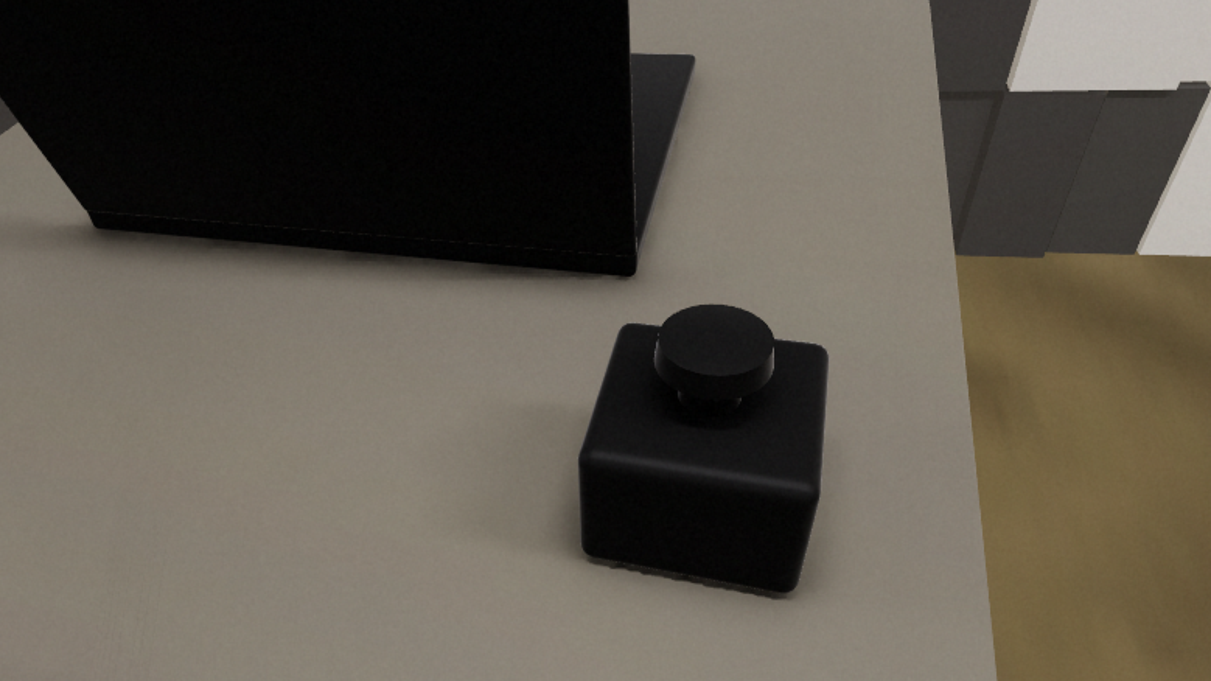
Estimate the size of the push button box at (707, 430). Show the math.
Real size ≈ 9.8 cm
Opposite edges: (680, 573), (731, 306)
Size in pixels = √((731 - 680)² + (573 - 306)²) = 272 px
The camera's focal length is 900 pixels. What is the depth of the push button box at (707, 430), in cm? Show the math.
Distance from the camera = focal length · real size / size in pixels = 900 · 9.8 / 272 = 32.4 cm
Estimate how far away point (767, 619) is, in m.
0.319
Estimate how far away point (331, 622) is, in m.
0.336
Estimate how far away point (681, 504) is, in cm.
30.4
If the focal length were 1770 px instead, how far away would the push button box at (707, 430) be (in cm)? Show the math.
Distance from the camera = focal length · real size / size in pixels = 1770 · 9.8 / 272 = 63.8 cm
